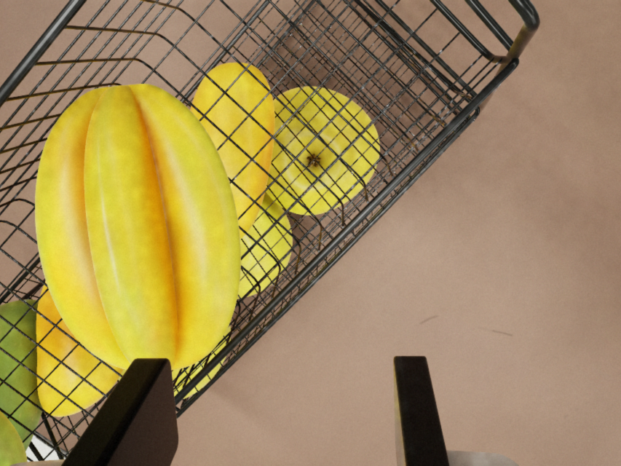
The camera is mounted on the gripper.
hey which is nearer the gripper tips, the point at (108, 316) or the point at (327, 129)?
the point at (108, 316)

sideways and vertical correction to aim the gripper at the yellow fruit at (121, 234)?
left: 5.6 centimeters / up: 1.7 centimeters

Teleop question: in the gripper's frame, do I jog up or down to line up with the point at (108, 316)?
down

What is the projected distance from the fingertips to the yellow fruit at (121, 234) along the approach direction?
6.4 centimeters

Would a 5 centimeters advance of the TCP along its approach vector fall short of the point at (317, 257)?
yep

